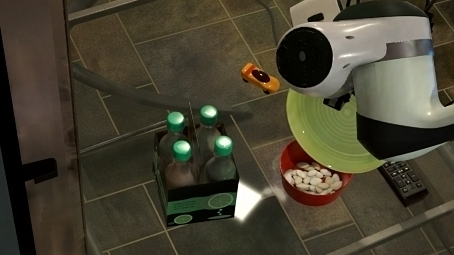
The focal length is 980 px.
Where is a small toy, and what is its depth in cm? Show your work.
Position in the image: (257, 76)
Opposite edges: (242, 69), (277, 89)
Size in the image = √((277 − 242)² + (89 − 69)²) = 40 px
Actual size ≈ 7.2 cm
Depth = focal length × actual size / size in the image = 980 × 7.2 / 40 = 176.4 cm
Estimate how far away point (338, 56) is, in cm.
109.5
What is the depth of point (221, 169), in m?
1.461
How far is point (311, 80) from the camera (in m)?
1.102
